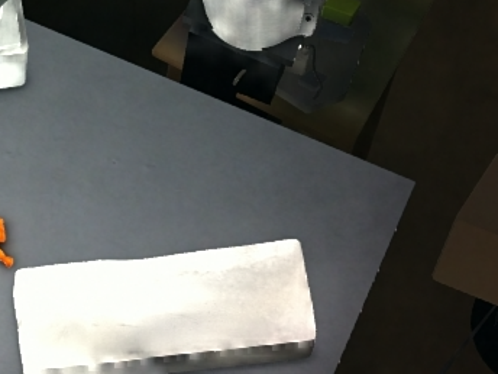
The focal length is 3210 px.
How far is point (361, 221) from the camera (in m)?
4.500
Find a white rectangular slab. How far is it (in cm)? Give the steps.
Pixel: (238, 302)
Edges: (19, 329), (311, 297)
Size in pixels = √((311 - 19)² + (329 - 297)²) = 294 px
Actual size ≈ 40.1 cm
Distance = focal length × actual size / size in pixels = 3210 × 40.1 / 294 = 437.8 cm
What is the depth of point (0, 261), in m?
4.475
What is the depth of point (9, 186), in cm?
452.0
